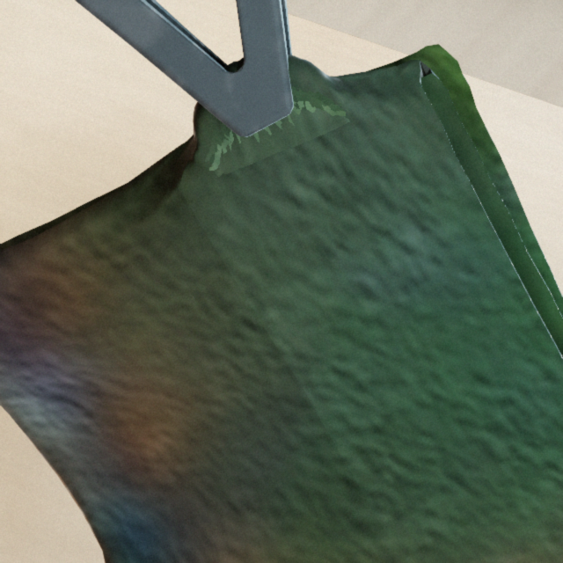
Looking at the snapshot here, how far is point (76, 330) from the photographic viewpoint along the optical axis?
1.723 feet

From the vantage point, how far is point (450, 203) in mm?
510

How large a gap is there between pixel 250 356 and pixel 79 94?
1.407 feet

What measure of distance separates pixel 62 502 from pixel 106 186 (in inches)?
7.98

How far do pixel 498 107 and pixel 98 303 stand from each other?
482 millimetres

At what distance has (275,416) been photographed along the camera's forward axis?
526 mm

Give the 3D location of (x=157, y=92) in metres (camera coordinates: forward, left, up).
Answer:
(0.941, 0.057, 0.087)

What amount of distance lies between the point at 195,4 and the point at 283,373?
20.52 inches

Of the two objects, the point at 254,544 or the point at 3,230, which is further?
the point at 3,230

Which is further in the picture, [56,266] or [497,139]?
[497,139]

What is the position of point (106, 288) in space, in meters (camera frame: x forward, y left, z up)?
(0.520, 0.045, -0.002)

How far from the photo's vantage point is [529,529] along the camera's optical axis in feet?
1.74

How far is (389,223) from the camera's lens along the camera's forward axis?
510mm

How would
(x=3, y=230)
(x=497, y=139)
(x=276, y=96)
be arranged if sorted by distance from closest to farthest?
(x=276, y=96) → (x=3, y=230) → (x=497, y=139)

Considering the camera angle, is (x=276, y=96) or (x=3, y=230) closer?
(x=276, y=96)

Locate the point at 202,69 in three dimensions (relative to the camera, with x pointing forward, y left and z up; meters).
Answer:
(0.483, 0.019, 0.050)

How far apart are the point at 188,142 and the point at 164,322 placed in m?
0.05

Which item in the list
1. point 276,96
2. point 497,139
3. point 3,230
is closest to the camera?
point 276,96

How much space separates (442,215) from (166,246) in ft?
0.23

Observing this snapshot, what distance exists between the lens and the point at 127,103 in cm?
92.9

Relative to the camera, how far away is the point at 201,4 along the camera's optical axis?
1.02 m

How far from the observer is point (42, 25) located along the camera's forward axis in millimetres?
978

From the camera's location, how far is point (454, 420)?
522 mm
